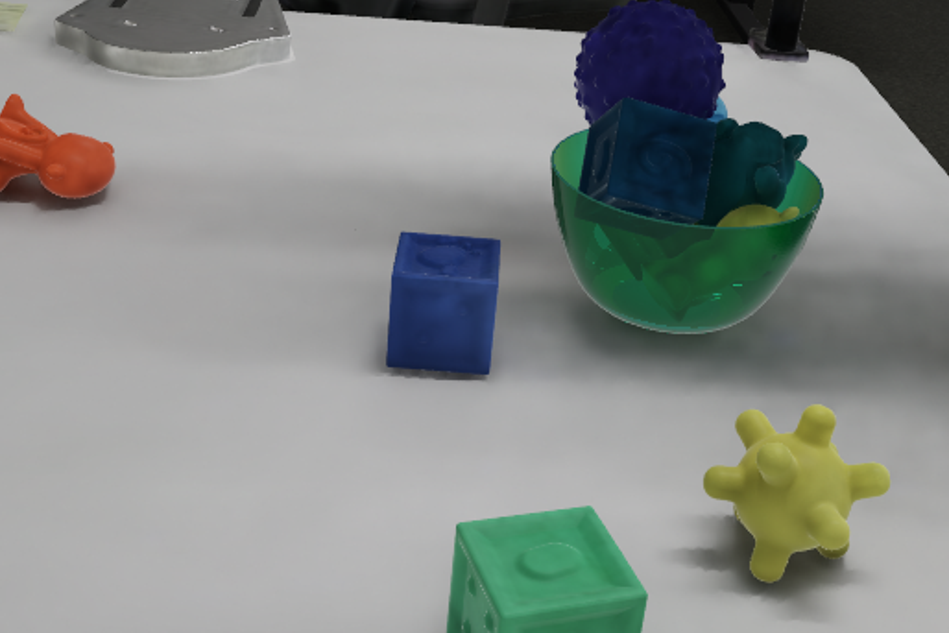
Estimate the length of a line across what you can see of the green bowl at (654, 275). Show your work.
Real size ≈ 12.8 cm
Opposite edges: (557, 220), (797, 256)
Size in pixels = √((797 − 557)² + (256 − 220)²) = 243 px
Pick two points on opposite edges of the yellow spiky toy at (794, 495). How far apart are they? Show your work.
Real size ≈ 6.5 cm
Opposite edges: (740, 439), (847, 549)
Size in pixels = √((847 − 740)² + (549 − 439)²) = 153 px
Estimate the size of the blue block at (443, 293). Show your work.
Real size ≈ 7.3 cm
Opposite edges: (437, 370), (448, 234)
Size in pixels = √((448 − 437)² + (370 − 234)²) = 136 px
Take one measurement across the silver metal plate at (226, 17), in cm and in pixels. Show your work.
Real size ≈ 18.3 cm
Opposite edges: (57, 18), (283, 18)
Size in pixels = 283 − 57 = 226 px
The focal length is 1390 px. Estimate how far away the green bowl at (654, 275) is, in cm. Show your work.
Distance = focal length × real size / size in pixels = 1390 × 12.8 / 243 = 73.2 cm
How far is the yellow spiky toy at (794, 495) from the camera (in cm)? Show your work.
Distance = focal length × real size / size in pixels = 1390 × 6.5 / 153 = 59.1 cm
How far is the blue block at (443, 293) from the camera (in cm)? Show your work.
Distance = focal length × real size / size in pixels = 1390 × 7.3 / 136 = 74.6 cm
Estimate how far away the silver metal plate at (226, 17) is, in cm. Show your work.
Distance = focal length × real size / size in pixels = 1390 × 18.3 / 226 = 112.6 cm
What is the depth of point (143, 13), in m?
1.155
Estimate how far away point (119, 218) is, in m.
0.844
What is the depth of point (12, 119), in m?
0.868
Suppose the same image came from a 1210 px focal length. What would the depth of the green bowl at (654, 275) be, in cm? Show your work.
Distance = focal length × real size / size in pixels = 1210 × 12.8 / 243 = 63.7 cm
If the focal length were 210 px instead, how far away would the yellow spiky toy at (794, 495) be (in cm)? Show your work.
Distance = focal length × real size / size in pixels = 210 × 6.5 / 153 = 8.9 cm
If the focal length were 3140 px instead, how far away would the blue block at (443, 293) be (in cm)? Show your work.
Distance = focal length × real size / size in pixels = 3140 × 7.3 / 136 = 168.5 cm
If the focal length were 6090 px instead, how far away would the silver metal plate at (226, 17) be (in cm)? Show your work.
Distance = focal length × real size / size in pixels = 6090 × 18.3 / 226 = 493.1 cm
